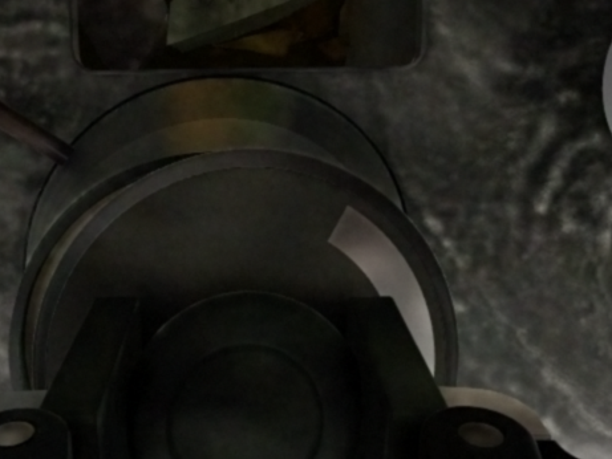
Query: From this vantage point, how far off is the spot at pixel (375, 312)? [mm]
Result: 109
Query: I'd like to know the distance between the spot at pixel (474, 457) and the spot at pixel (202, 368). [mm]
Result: 43
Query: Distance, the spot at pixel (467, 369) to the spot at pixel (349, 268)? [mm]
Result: 208
